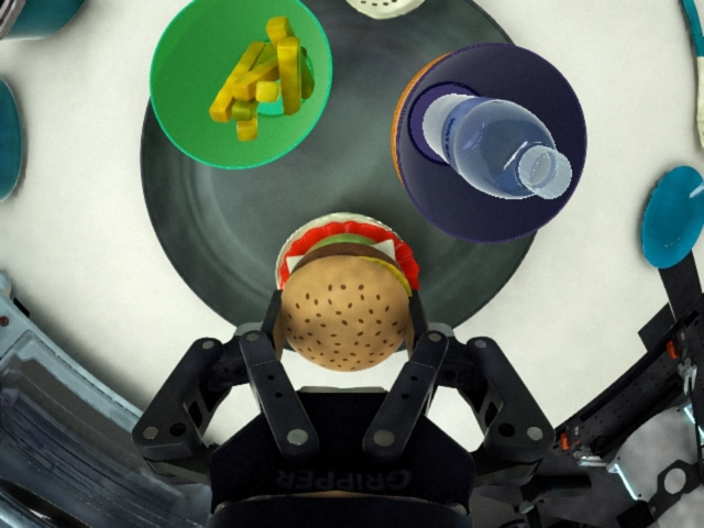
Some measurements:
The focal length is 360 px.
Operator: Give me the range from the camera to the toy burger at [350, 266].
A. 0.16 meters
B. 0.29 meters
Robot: A
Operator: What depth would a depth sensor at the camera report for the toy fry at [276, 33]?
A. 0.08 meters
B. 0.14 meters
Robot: B
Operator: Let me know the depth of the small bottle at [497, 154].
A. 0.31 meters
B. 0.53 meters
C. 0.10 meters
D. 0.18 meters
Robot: C
